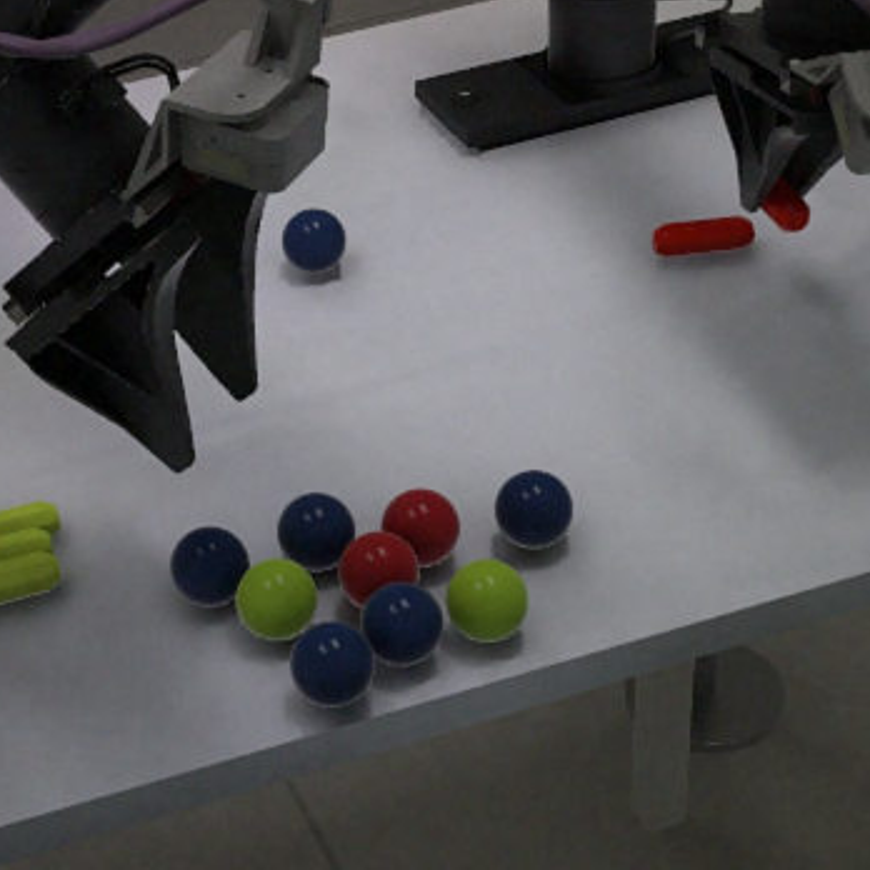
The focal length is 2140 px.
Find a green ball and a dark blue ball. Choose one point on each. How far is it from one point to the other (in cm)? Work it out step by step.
Green ball: at (488, 586), depth ≈ 85.9 cm
Dark blue ball: at (403, 611), depth ≈ 85.1 cm
Difference in the image plane ≈ 3.6 cm
Depth difference = 85.9 - 85.1 = 0.8 cm
Straight-line distance = √(difference in the image plane² + depth difference²) = √(3.6² + 0.8²) = 3.7 cm
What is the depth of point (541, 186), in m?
1.188
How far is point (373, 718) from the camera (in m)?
0.848
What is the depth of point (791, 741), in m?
1.856
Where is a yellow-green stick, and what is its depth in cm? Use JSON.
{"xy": [41, 516], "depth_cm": 94.4}
